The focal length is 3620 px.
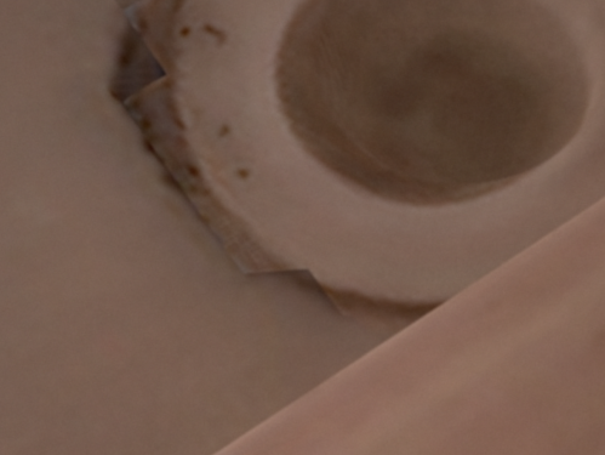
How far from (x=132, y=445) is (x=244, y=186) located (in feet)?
0.12

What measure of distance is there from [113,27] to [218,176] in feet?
0.07

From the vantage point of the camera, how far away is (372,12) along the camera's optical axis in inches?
17.40

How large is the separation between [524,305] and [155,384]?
0.495 feet

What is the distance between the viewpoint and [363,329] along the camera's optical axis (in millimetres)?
409

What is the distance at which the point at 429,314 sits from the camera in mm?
267

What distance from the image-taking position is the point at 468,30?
17.54 inches

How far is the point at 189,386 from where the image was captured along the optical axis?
0.41m

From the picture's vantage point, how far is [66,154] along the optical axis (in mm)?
416

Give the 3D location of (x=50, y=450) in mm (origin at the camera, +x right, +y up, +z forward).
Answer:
(-28, -25, 400)

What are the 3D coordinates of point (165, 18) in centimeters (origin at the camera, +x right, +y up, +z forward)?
(-1.6, 2.5, 42.9)

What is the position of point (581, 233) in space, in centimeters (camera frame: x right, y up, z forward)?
(2.0, 0.0, 26.3)

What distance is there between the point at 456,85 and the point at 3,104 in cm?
5.9

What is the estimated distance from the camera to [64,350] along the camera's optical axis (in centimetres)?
40.6

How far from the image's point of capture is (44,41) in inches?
16.57

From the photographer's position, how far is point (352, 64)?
1.446 feet

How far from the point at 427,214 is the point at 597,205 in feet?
0.49
